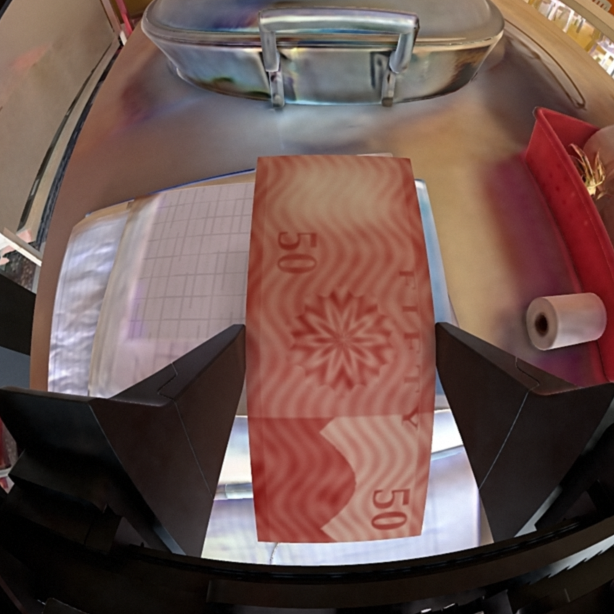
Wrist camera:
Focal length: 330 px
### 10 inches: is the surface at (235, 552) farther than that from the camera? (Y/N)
N

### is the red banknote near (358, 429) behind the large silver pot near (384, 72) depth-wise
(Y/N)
N

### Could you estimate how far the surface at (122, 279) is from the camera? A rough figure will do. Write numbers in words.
Seven inches

